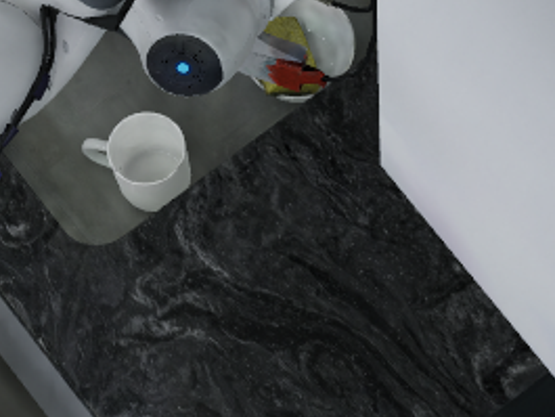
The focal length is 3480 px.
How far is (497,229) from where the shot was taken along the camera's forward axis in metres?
2.705

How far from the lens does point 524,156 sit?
2.468 meters

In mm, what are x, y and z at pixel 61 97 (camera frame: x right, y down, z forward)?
(-224, -115, 3607)

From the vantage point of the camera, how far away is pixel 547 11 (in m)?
2.165

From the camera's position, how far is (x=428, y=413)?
334.9 cm

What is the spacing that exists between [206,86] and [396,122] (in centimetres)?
38.4

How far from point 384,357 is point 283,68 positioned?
1.000ft

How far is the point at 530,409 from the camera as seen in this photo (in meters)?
3.936

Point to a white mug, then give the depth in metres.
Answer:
(143, 168), 3.577 metres

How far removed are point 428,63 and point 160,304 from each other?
0.898m

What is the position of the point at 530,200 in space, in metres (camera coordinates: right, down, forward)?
(0.184, -0.006, 2.540)

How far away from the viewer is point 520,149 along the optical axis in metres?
2.467

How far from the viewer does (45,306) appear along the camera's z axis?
3.393 m

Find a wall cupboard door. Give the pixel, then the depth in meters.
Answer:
(486,93), 2.444 meters

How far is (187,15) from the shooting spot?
10.189ft
